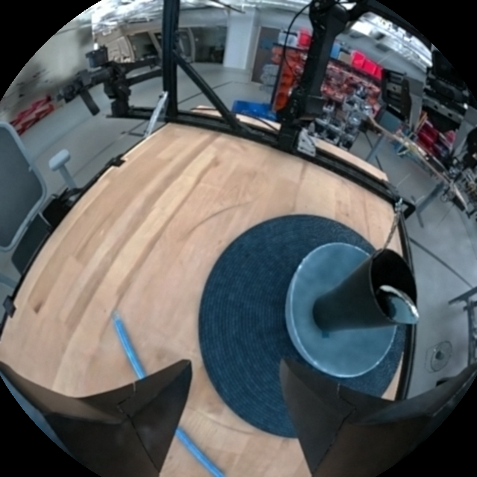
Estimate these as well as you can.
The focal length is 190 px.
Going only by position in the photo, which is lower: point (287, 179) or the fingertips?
The fingertips are lower in the photo.
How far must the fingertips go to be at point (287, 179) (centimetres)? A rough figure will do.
39 centimetres.
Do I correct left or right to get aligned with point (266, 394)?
For point (266, 394), it's right.
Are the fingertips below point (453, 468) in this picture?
No.
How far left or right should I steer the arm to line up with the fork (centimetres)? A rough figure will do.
About 13 centimetres to the right.
